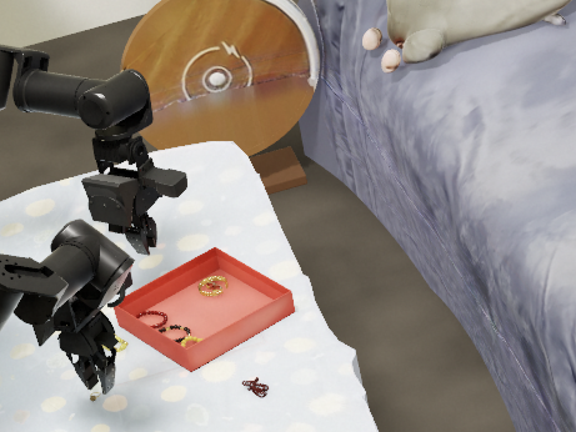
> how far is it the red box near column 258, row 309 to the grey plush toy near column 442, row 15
Around 1.08 m.
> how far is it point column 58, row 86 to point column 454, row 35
Around 1.09 m.
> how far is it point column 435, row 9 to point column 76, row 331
Around 1.45 m.
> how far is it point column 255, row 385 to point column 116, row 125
Around 0.56 m.
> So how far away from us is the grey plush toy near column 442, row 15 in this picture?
Around 5.20 m.
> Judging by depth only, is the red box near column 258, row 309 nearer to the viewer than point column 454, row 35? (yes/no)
Yes.
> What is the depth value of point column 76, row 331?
Around 4.10 m.
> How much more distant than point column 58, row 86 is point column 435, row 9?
Around 0.79 m.
